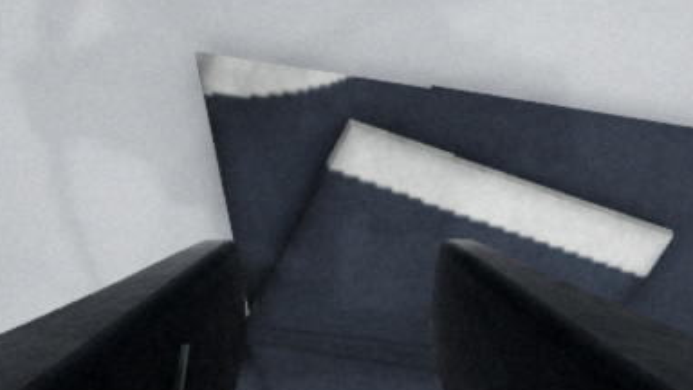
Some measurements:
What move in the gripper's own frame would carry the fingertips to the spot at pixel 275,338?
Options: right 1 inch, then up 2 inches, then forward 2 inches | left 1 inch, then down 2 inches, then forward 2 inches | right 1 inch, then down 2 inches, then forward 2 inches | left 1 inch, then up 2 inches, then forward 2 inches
left 1 inch, then down 2 inches, then forward 2 inches
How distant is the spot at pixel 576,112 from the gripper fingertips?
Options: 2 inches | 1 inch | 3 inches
3 inches
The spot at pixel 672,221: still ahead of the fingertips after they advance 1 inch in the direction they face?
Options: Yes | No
Yes
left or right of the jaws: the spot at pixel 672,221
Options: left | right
right
